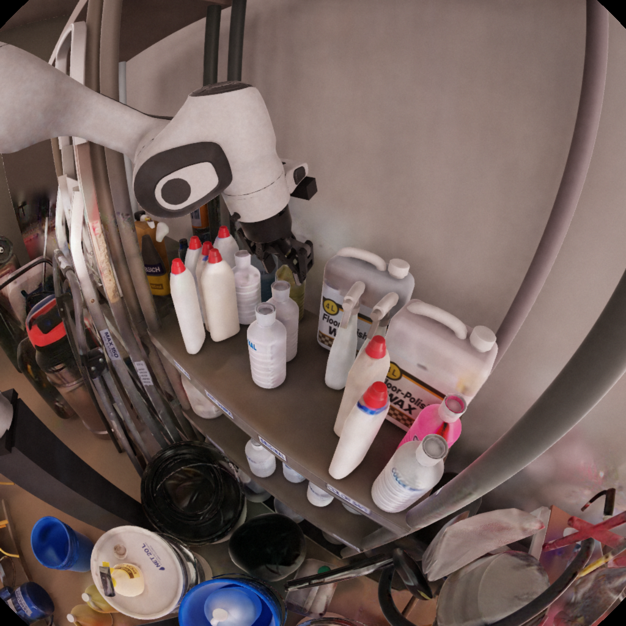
Camera-to-white ribbed bottle located at [269, 376] range? [cm] Leave out the unit. -> 64.2
How distant is the step ladder located at [76, 200] from the white ribbed bottle located at [269, 376]? [cm] Leave out the unit. -> 63.2
Estimate the distance from the camera to the step ladder located at [76, 200]. [cm] Leave out the unit. -> 49.1
Report the point-to-point distance between the surface at [578, 168] and the surface at [87, 358]. [cm] Leave out the unit. -> 113.8
What's the distance to the surface at [578, 168] from the camera position? [cm] Leave out the unit. -> 29.0
The surface at [570, 183] or the surface at [337, 285], farther from camera? -> surface at [337, 285]
Determine the distance from the surface at [337, 285] to the surface at [197, 194]. [cm] Leave out the unit. -> 41.2
